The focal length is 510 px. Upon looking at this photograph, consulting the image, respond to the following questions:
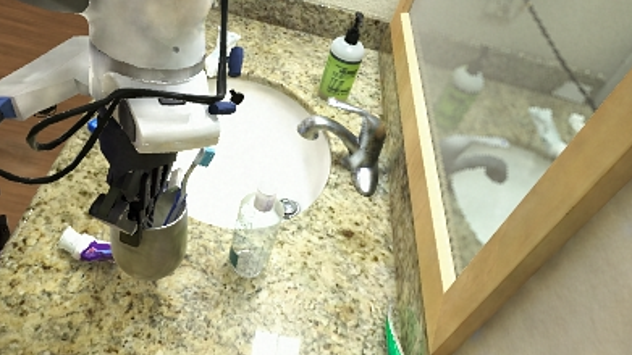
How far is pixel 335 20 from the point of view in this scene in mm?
1228

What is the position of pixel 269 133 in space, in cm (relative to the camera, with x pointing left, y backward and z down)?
(10.5, -111.9, -9.6)

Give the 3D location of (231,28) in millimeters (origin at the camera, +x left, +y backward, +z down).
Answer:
(195, -1180, -339)

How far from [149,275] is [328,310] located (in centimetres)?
26.1

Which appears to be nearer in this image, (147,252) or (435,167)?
(147,252)

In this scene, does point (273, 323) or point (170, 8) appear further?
point (273, 323)

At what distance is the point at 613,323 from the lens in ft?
1.228

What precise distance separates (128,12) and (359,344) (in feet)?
1.670

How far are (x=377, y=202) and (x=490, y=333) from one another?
38.9 centimetres

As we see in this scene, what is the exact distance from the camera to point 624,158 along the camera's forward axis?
383 mm

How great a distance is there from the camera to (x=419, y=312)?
660mm

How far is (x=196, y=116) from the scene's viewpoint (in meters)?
0.377

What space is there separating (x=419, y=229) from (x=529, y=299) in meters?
0.258

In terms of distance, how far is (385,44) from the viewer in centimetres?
121.7

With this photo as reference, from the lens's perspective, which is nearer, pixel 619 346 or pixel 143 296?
pixel 619 346

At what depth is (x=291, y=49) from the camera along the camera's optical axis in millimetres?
1182

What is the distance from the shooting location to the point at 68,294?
0.615m

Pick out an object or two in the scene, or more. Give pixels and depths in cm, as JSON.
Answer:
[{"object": "green tube", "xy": [393, 344], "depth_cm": 66.4}, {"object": "metal tap", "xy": [367, 165], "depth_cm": 91.1}, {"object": "green soap bottle", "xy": [349, 57], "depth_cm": 99.2}, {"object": "clear bottle", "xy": [251, 225], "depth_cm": 62.2}]
